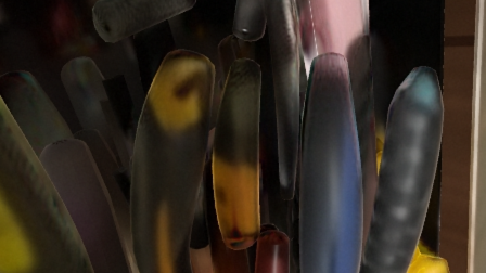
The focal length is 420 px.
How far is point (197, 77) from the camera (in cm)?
11.5
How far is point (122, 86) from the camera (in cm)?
14.4
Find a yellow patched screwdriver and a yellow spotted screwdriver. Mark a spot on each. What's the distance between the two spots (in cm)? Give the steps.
Yellow patched screwdriver: at (156, 181), depth ≈ 11.7 cm
Yellow spotted screwdriver: at (22, 206), depth ≈ 8.1 cm
Gap in the image plane ≈ 2.4 cm
Depth gap = 11.7 − 8.1 = 3.6 cm
Total distance = √(gap in the image plane² + depth gap²) = √(2.4² + 3.6²) = 4.3 cm
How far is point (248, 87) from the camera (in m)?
0.119
